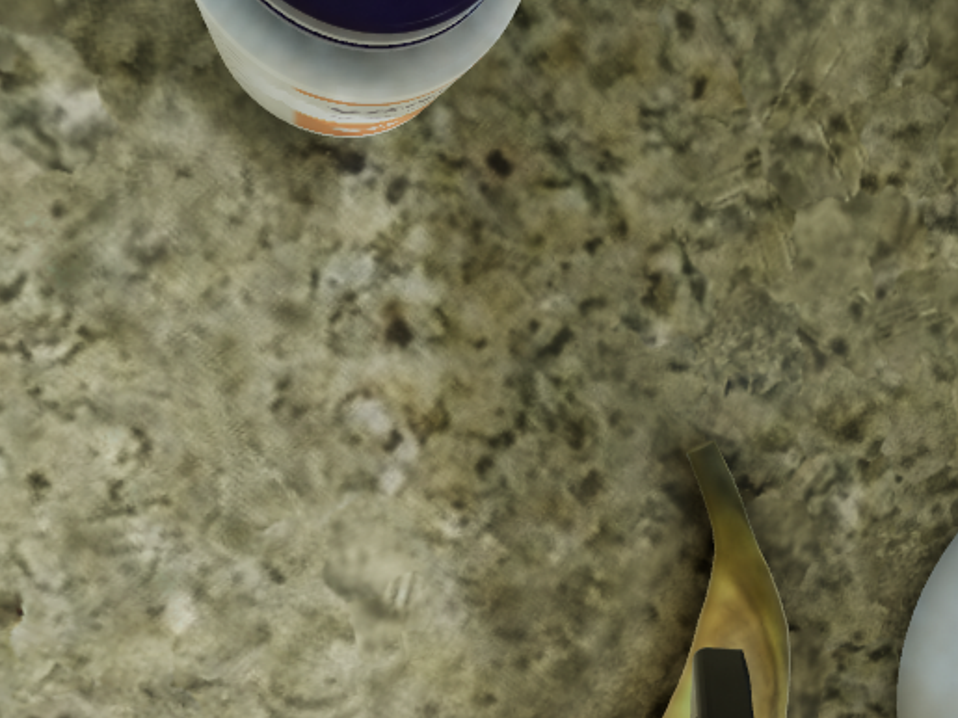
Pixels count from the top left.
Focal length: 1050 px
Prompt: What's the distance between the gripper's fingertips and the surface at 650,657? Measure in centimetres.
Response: 11.5

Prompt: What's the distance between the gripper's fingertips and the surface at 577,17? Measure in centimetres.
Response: 16.2

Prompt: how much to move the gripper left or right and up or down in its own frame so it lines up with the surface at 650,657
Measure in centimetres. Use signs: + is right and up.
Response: -3.6, -3.4

